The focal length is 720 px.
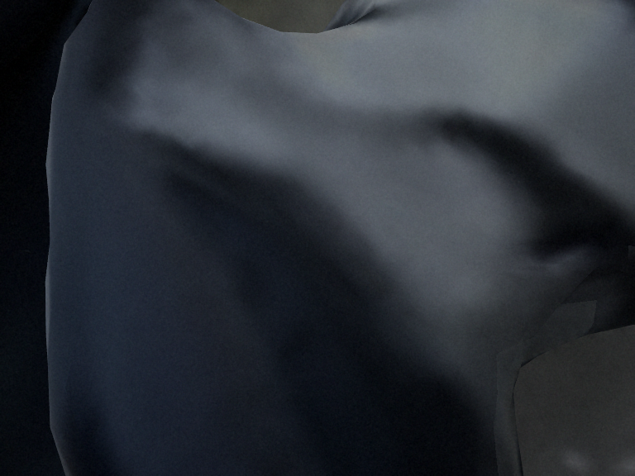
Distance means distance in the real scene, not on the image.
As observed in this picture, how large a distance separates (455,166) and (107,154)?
45 millimetres

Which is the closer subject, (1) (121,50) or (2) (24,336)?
(1) (121,50)

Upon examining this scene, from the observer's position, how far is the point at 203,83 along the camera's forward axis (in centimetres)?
9.2

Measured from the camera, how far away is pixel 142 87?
0.090 metres

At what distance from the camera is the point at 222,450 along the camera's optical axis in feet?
0.256

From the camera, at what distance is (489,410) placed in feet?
0.325

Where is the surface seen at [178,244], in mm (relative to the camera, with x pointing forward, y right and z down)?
(77, -15, 1)

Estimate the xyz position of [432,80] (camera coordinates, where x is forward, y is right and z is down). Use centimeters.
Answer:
(10.4, 1.7, -2.3)

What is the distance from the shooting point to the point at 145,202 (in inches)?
3.12

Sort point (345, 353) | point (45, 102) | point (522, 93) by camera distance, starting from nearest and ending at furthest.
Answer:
point (345, 353), point (522, 93), point (45, 102)

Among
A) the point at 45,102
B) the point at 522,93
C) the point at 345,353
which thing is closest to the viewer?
the point at 345,353

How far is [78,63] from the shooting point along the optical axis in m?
0.091

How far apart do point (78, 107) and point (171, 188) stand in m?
0.021

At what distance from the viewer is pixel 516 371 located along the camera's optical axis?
108 mm

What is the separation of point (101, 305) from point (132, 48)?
3.2 cm

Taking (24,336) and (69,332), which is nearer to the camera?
(69,332)

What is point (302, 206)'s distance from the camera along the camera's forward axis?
9.1 cm

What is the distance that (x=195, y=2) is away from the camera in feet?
0.318

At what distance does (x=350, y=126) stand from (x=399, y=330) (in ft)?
0.092

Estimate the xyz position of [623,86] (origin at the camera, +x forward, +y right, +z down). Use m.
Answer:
(0.094, 0.040, -0.020)

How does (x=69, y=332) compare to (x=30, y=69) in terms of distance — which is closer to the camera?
(x=69, y=332)

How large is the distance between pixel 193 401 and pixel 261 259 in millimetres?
17
